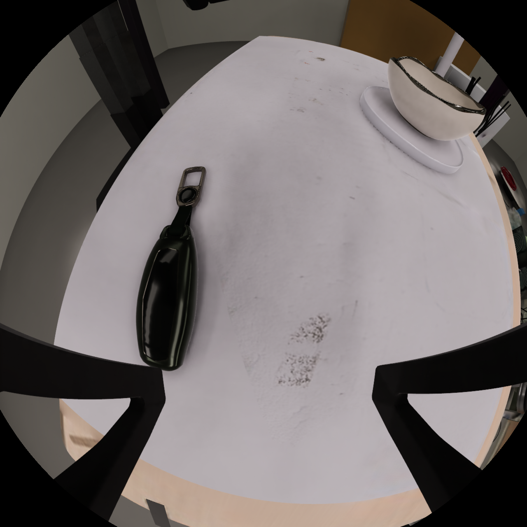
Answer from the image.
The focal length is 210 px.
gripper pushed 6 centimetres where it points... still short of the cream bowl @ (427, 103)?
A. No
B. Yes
A
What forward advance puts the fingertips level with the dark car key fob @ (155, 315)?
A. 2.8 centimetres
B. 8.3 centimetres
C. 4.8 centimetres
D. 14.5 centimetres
C
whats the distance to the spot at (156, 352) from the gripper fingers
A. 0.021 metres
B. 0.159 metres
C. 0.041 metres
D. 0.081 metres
D
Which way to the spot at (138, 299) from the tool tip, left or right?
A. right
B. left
B
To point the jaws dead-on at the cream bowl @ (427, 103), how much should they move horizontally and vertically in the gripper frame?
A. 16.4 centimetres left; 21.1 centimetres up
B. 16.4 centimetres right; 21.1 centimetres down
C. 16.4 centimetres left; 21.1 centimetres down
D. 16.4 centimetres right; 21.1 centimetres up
D
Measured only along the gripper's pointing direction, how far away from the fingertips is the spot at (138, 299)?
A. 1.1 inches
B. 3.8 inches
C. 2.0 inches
C
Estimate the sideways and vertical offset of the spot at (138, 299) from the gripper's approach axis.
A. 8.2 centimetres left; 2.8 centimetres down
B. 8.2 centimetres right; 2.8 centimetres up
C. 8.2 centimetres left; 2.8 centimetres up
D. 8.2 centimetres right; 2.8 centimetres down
C
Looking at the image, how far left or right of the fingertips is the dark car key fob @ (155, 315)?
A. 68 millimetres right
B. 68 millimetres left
B
